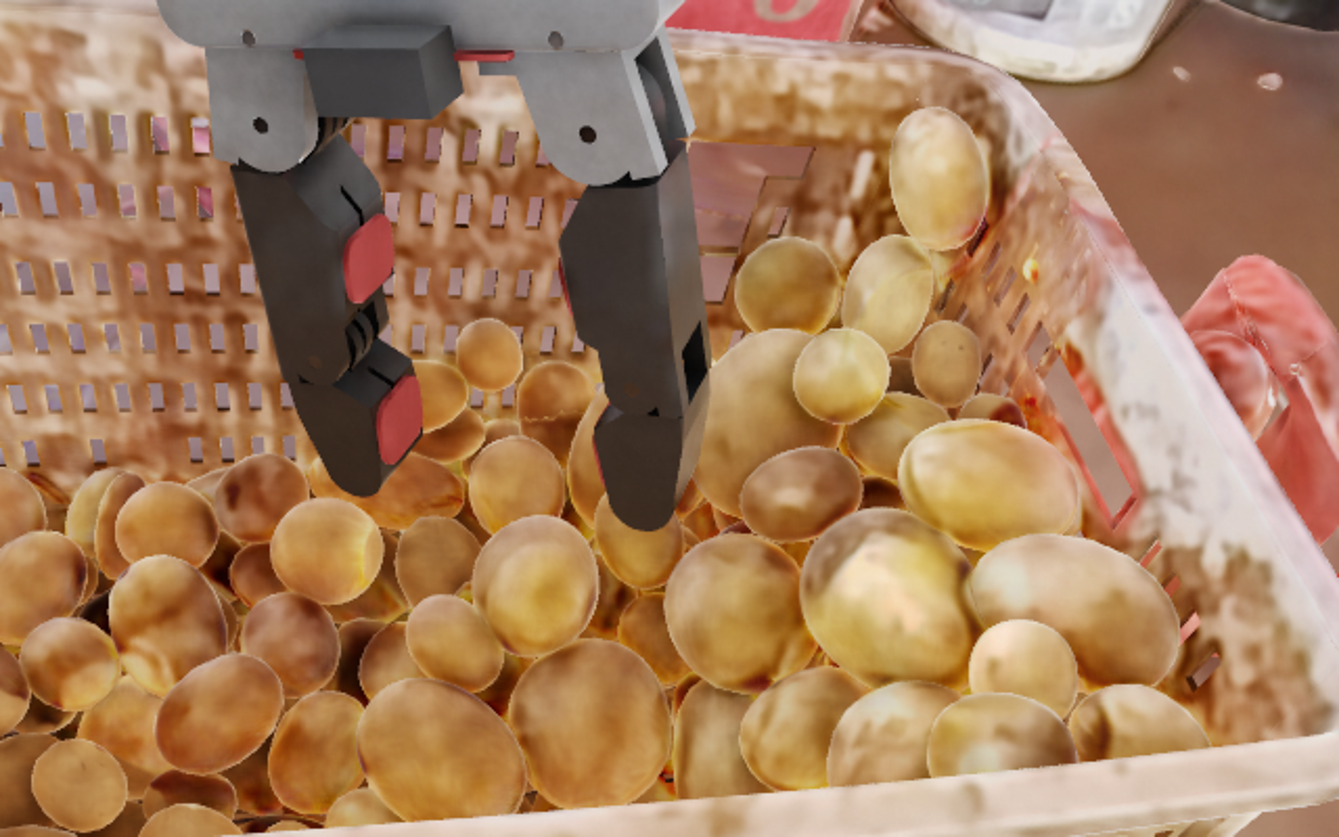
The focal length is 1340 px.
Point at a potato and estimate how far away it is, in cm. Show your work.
Location: (545, 557)
Edge pixels: (483, 620), (592, 548)
Apparent span = √((592 − 483)² + (620 − 548)²) = 131 px
True span ≈ 5.6 cm
Depth = focal length × true span ÷ apparent span = 1340 × 5.6 ÷ 131 = 57.3 cm
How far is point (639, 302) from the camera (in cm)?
45.6
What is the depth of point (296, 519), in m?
0.600
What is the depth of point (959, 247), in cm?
61.1
